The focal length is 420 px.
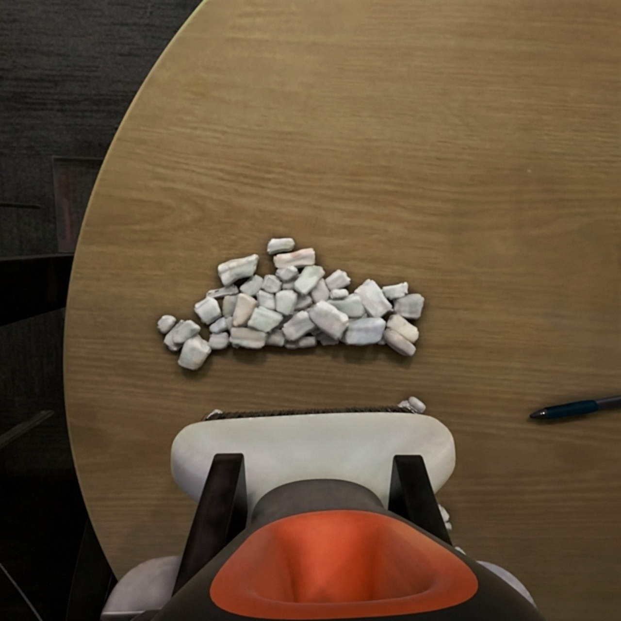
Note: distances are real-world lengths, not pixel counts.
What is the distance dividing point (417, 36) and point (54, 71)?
3.315 ft

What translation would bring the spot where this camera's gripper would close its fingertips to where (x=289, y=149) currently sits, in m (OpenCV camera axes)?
(-0.018, -0.171, 0.222)

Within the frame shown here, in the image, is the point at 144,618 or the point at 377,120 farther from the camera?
the point at 377,120

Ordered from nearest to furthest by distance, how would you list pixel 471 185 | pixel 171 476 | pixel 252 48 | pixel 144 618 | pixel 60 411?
pixel 144 618 → pixel 252 48 → pixel 471 185 → pixel 171 476 → pixel 60 411

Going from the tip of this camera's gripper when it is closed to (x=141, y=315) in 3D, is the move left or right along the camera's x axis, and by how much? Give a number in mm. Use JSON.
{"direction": "left", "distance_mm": 143}

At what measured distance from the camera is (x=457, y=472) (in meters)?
0.381

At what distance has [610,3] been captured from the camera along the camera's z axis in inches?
12.63

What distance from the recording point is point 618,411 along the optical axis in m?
0.376

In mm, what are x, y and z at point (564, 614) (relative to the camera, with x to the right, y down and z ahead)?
(250, 299, 410)

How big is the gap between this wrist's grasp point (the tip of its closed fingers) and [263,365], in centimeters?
25.4

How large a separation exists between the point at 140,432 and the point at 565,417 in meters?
0.378

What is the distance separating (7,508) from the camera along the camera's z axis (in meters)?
1.153

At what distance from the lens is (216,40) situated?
0.316 meters

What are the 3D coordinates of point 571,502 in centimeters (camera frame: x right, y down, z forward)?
(24.4, 17.9, 39.0)

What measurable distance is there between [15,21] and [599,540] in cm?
141.5

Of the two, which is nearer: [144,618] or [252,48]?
[144,618]

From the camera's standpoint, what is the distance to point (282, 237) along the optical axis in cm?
34.2

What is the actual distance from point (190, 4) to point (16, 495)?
1.342 m

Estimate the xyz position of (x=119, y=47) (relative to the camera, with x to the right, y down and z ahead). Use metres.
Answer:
(-0.446, -0.614, 0.974)

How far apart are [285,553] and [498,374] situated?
35.7 centimetres

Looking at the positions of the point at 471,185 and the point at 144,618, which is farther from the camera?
the point at 471,185

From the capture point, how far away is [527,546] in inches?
15.59

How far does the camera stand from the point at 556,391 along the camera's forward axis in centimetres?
37.1

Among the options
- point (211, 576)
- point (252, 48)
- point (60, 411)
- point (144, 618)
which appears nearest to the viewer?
point (211, 576)

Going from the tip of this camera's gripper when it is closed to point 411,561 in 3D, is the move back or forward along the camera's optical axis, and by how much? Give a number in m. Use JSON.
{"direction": "back", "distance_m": 0.069}

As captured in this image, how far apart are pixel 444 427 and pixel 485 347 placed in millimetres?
175

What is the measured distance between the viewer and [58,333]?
3.538 feet
